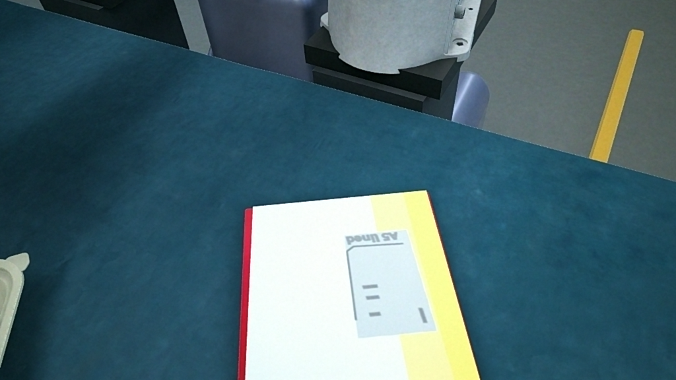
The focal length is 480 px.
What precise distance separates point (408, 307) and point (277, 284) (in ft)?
0.321

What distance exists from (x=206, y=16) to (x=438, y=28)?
0.399m

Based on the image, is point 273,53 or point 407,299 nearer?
point 407,299

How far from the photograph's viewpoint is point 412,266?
1.193 feet

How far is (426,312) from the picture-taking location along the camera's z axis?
1.111ft

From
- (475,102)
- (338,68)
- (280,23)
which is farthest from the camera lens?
(475,102)

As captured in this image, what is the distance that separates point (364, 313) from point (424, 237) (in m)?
0.081

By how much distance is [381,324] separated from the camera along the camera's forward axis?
33.4 cm

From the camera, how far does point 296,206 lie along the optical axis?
1.340 ft

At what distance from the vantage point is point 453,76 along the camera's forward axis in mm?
543

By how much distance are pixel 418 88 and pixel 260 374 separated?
342 mm

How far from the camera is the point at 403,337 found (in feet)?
1.074

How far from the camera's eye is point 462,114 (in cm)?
102.1

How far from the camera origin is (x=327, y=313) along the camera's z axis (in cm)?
34.2

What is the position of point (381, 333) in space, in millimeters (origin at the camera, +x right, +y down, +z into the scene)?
(30, 98, 330)

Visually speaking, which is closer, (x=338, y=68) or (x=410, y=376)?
(x=410, y=376)

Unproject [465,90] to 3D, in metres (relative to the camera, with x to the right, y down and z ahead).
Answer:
(0.281, -0.221, 1.064)

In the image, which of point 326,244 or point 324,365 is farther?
point 326,244

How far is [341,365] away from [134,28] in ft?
2.181

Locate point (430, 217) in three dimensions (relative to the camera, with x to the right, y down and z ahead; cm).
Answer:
(7.5, 2.2, 39.4)

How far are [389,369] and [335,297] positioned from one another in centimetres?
6.5

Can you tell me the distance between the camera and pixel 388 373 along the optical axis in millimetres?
312

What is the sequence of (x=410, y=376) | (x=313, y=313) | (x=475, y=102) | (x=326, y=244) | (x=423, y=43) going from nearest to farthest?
(x=410, y=376) < (x=313, y=313) < (x=326, y=244) < (x=423, y=43) < (x=475, y=102)
